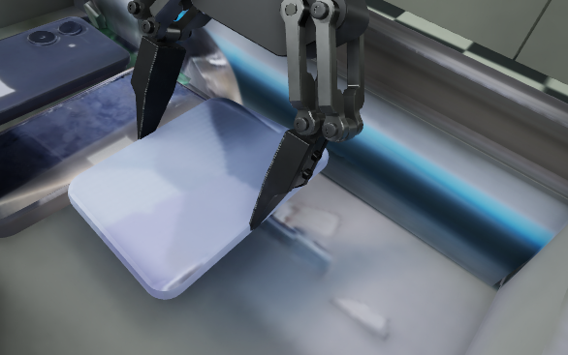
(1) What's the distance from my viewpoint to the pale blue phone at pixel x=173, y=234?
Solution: 20.8 centimetres
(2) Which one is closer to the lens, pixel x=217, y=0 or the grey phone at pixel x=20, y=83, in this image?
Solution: pixel x=217, y=0
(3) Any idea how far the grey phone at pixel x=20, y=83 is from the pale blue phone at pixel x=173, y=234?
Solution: 18.3 centimetres
